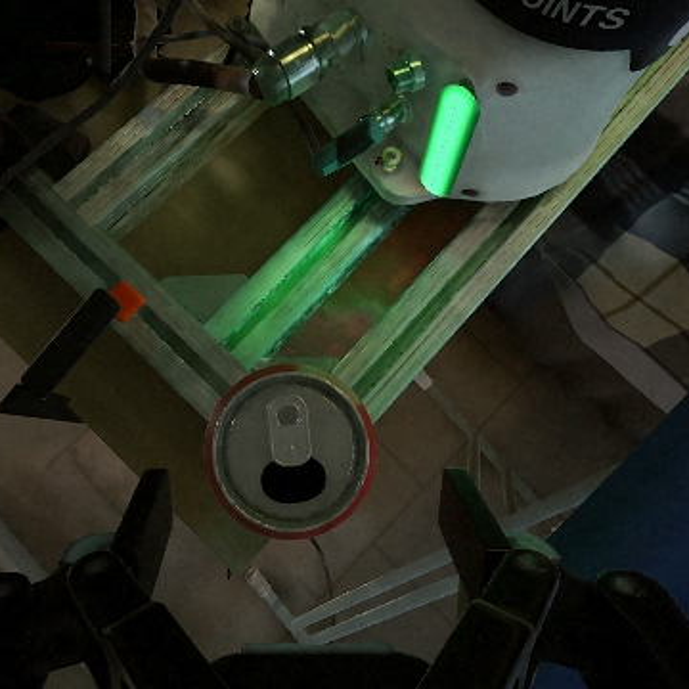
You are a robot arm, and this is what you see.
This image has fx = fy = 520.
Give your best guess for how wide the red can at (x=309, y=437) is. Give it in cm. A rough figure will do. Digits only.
6

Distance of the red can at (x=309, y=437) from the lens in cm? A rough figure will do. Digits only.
18

